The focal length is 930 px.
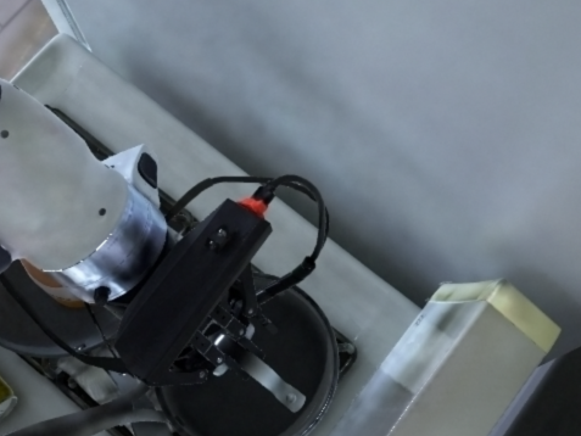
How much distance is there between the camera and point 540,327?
2.318 ft

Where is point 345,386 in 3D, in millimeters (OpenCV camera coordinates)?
(56, 173, 957)

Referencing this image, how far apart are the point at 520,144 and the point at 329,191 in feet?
1.362

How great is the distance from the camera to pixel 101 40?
1117 mm

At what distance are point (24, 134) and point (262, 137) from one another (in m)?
0.410

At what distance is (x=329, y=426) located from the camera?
3.104 ft

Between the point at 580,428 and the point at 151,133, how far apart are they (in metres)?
0.661

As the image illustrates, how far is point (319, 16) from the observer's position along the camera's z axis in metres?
0.617

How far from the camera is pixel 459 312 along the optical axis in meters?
0.739

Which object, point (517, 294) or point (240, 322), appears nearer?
point (517, 294)

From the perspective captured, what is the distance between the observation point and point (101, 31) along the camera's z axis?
1077 millimetres

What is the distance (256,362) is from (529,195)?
0.975ft

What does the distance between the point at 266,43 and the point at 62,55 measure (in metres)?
0.406

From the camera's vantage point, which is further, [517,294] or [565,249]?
[517,294]

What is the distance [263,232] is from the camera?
0.651 m

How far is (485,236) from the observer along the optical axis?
748 mm

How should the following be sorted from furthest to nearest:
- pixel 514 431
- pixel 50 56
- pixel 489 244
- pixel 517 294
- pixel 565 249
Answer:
pixel 514 431 → pixel 50 56 → pixel 489 244 → pixel 517 294 → pixel 565 249

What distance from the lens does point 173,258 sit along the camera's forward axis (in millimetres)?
660

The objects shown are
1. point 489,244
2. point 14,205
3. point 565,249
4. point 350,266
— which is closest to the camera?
point 14,205

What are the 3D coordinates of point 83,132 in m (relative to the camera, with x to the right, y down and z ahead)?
(-0.228, -0.095, 1.034)

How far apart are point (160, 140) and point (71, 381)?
274 millimetres

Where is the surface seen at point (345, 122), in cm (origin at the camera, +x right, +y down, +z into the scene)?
(4.5, -7.8, 75.5)

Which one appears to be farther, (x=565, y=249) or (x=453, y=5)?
(x=565, y=249)
